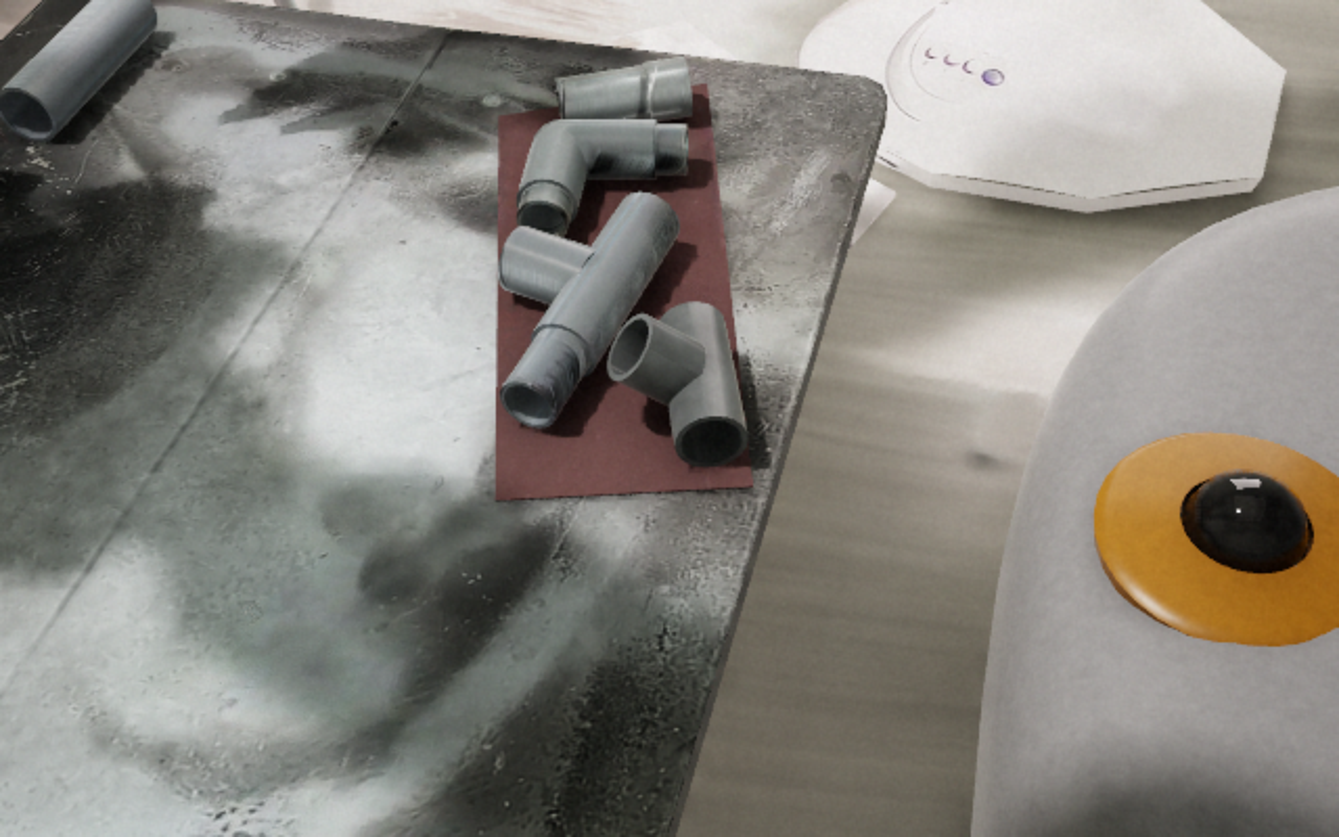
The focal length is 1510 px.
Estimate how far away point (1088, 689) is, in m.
0.495
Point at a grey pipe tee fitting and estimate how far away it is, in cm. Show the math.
Pixel: (681, 342)
Endpoints: (661, 319), (690, 464)
Apparent size = √((690 - 661)² + (464 - 319)²) = 148 px
Physical size ≈ 5.4 cm
Distance = focal length · physical size / apparent size = 1510 · 5.4 / 148 = 55.1 cm
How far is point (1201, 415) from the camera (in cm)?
56.3
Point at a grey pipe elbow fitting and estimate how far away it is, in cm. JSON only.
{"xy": [557, 174], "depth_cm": 64.3}
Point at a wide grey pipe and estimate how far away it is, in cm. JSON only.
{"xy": [47, 84], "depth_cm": 70.9}
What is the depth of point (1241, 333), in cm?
59.2
